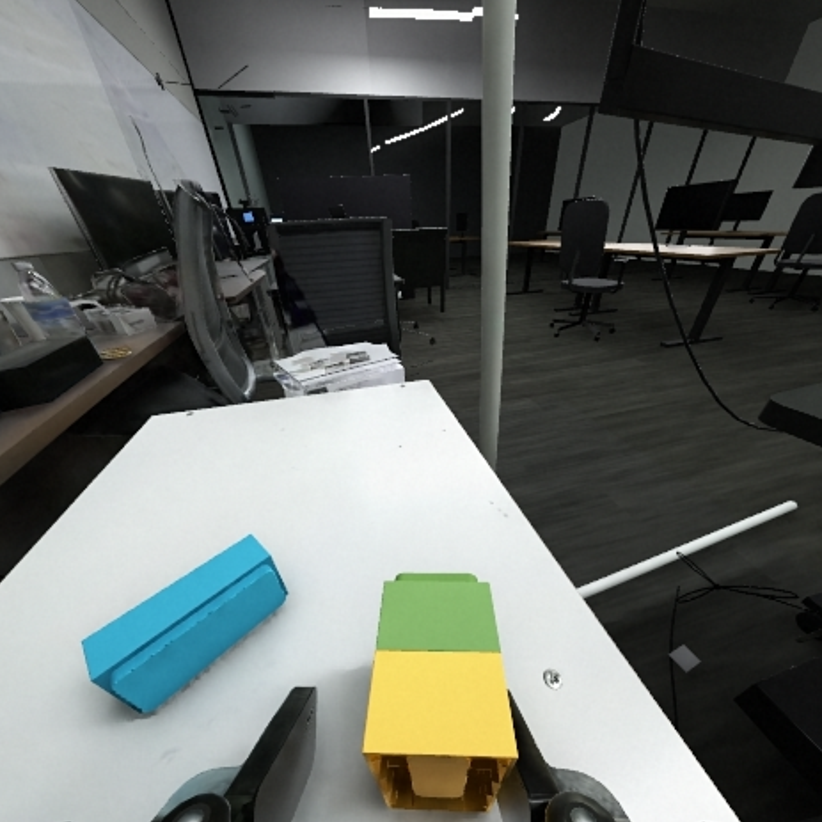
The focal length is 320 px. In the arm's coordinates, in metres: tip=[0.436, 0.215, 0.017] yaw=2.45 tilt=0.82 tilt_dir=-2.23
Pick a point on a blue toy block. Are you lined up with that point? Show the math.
Blue toy block: pixel (169, 620)
Where the gripper would land, going straight down: (405, 738)
Gap right in the image ≈ -0.090 m
Gap up in the image ≈ 0.027 m
Image right, in the arm's axes = (cos(yaw), sin(yaw)) = (cos(2.45), sin(2.45)) = (-0.770, 0.638)
Image up, in the arm's axes = (-sin(yaw), cos(yaw)) = (-0.638, -0.770)
Move = gap right × image right + gap up × image up = -0.090 × (-0.770, 0.638) + 0.027 × (-0.638, -0.770) = (0.052, -0.078) m
Target = tip + move = (0.436, 0.215) + (0.052, -0.078) = (0.488, 0.137) m
Distance to move = √(0.052² + (-0.078)²) = 0.094 m
Lined up (within 0.02 m)? 0.094 ≥ 0.02, so no
